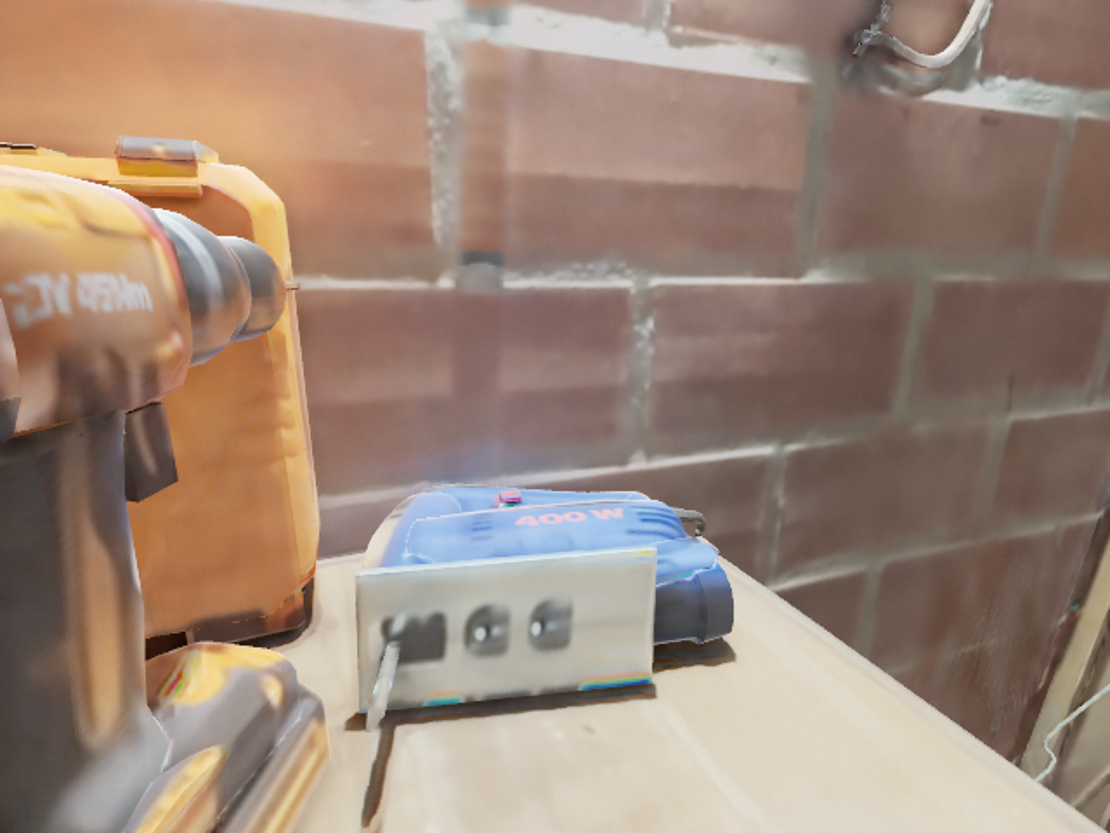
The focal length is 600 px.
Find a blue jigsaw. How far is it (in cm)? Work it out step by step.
Pixel: (590, 623)
Edges: (355, 617), (717, 554)
Size in the image = sqrt((717 - 355)^2 + (617 - 554)^2) = 367 px
Actual size ≈ 19.3 cm
Distance = focal length * actual size / size in the image = 600 * 19.3 / 367 = 31.6 cm
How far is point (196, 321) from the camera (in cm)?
19.2
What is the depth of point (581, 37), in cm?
40.7
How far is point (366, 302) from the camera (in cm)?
40.2
